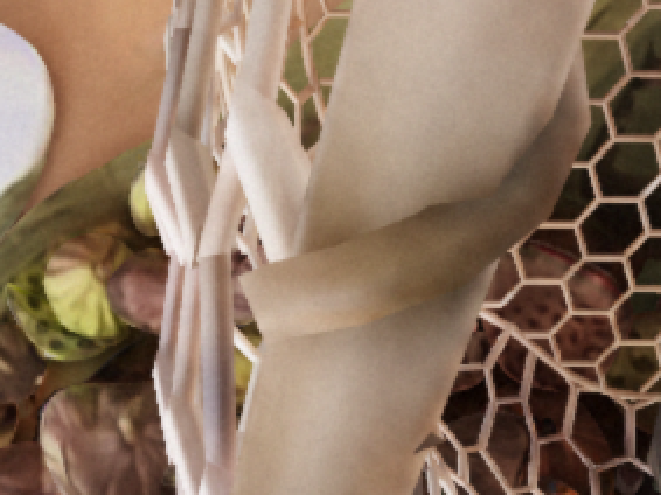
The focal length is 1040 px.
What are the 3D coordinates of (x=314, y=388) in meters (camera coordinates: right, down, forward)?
(-0.001, 0.006, 0.041)

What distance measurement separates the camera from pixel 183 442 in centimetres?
11.6

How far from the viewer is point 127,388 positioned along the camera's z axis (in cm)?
91.0

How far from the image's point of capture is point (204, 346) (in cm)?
8.7

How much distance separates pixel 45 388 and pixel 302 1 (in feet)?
2.494

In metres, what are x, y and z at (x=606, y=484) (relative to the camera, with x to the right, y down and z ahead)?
(0.191, 0.164, 0.744)

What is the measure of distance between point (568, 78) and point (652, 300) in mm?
828

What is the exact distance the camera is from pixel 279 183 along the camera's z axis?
0.057 metres

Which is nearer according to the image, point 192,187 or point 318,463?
point 318,463

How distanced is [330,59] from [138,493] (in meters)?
0.454

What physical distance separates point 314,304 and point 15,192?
1199mm

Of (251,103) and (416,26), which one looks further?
(251,103)

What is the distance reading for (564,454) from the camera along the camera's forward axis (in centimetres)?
73.6

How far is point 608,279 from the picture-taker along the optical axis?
2.388 feet

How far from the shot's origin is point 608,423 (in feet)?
2.574

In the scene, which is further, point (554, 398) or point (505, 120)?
point (554, 398)

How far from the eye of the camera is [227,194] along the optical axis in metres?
0.079
